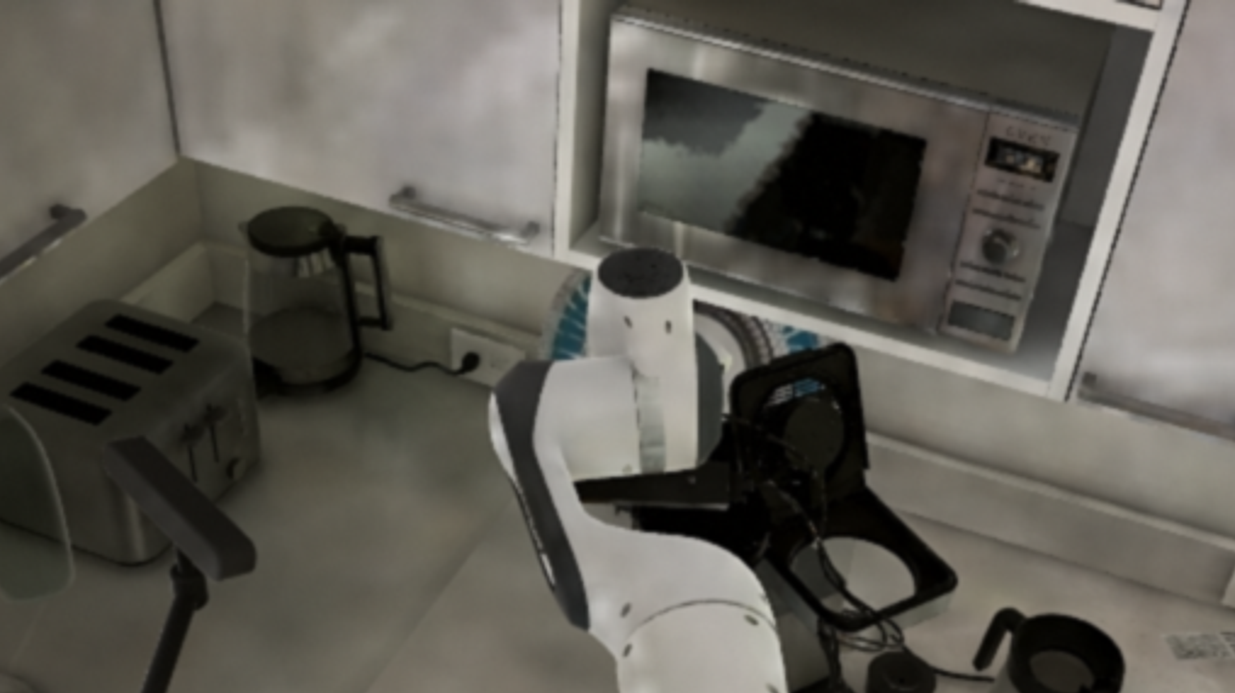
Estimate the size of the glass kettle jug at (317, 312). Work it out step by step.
Real span: about 25.8 cm
Endpoints: (303, 206), (327, 378)
Span in pixels = sqrt((327 - 303)^2 + (378 - 206)^2) = 174 px
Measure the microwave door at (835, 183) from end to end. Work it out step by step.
Real span: about 38.8 cm
Endpoints: (605, 126), (964, 216)
Span in pixels = sqrt((964 - 605)^2 + (216 - 126)^2) = 370 px
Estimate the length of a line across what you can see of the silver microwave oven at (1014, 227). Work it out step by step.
Real span: about 8.3 cm
Endpoints: (965, 214), (1047, 236)
Span in pixels = sqrt((1047 - 965)^2 + (236 - 214)^2) = 85 px
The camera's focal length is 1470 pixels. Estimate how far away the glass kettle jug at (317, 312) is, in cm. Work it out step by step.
Depth = focal length * real span / span in pixels = 1470 * 25.8 / 174 = 218.0 cm
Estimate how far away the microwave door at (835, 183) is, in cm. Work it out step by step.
Depth = focal length * real span / span in pixels = 1470 * 38.8 / 370 = 154.2 cm
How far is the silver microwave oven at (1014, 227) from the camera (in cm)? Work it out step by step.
Depth = focal length * real span / span in pixels = 1470 * 8.3 / 85 = 143.5 cm
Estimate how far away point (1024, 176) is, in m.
1.417
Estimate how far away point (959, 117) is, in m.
1.404
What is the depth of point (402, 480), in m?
2.092
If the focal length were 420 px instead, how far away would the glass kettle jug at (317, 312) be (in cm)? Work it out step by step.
Depth = focal length * real span / span in pixels = 420 * 25.8 / 174 = 62.3 cm
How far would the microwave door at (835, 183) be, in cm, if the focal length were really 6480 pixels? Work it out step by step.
Depth = focal length * real span / span in pixels = 6480 * 38.8 / 370 = 679.5 cm
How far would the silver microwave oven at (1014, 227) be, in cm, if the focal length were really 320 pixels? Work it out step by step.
Depth = focal length * real span / span in pixels = 320 * 8.3 / 85 = 31.2 cm
